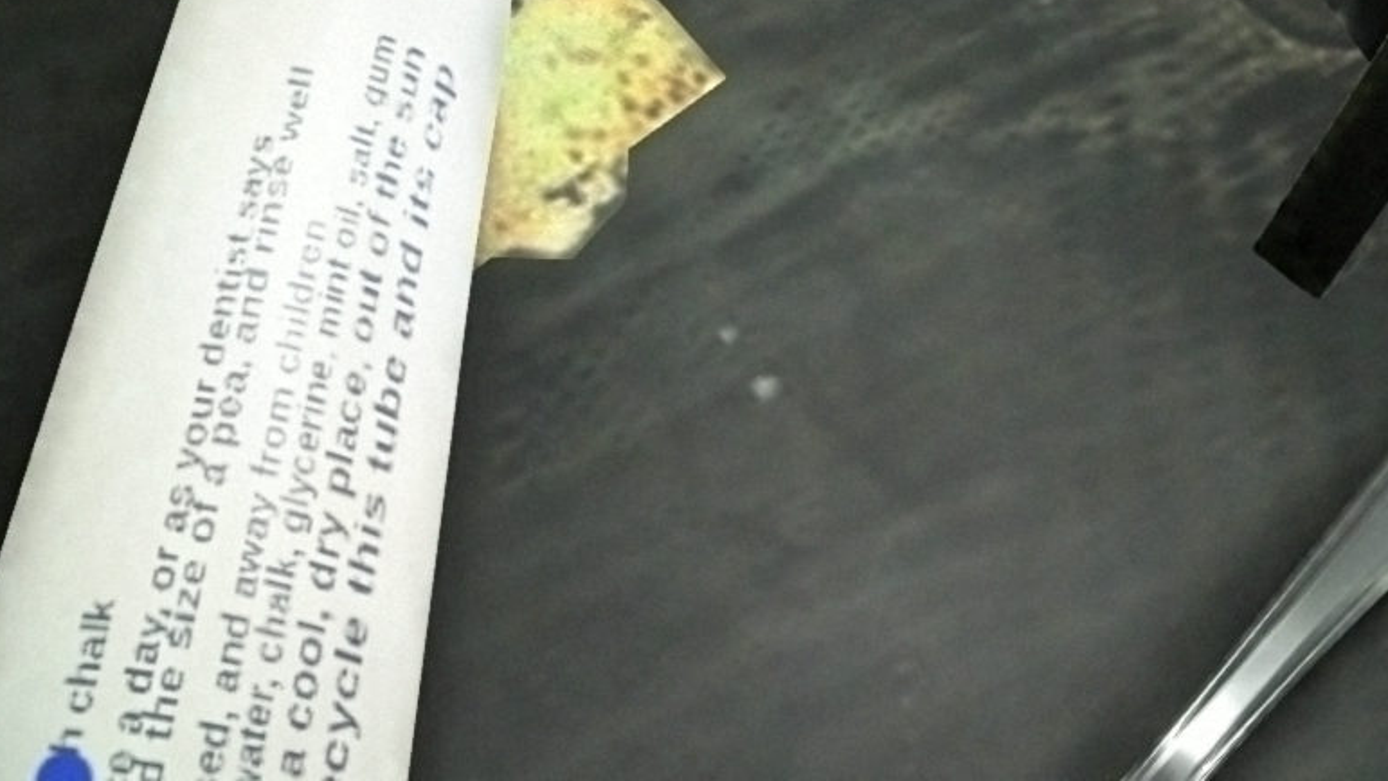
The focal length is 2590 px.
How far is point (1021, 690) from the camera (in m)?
0.269
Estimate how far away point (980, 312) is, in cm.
29.4
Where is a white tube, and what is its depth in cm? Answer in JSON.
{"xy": [346, 152], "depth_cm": 25.6}
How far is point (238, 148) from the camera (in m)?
0.255
